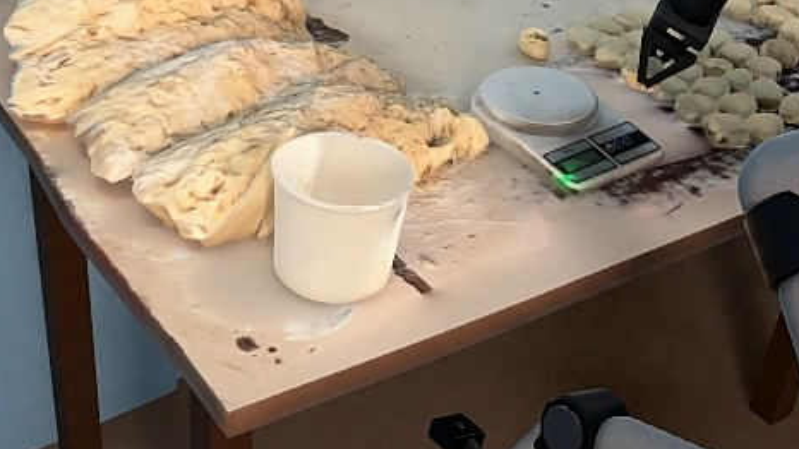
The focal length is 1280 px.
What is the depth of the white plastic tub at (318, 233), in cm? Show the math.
Real size ≈ 17.8 cm
Edge pixels: (342, 132), (342, 303)
Size in pixels = 303 - 132 = 171 px
Distance = focal length × real size / size in pixels = 1280 × 17.8 / 171 = 133.2 cm
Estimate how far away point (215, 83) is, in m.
1.43
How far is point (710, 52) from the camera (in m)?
1.73
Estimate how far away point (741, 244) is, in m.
2.96
